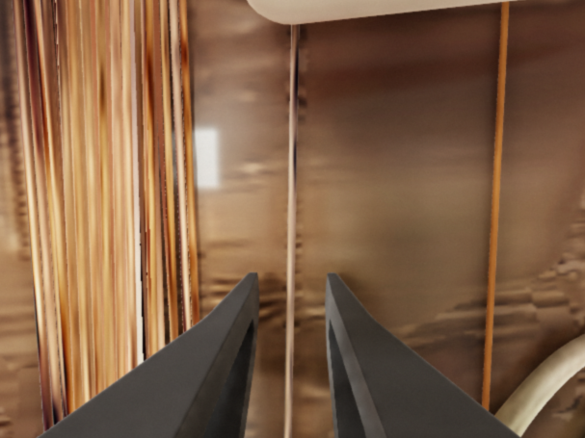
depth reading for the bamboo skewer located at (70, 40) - 11.4 cm.
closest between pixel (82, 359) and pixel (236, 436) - Pixel (236, 436).
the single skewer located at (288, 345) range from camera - 12.3 cm.
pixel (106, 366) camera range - 11.6 cm.
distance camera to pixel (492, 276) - 12.1 cm.
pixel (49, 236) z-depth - 12.6 cm.
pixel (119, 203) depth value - 11.5 cm.
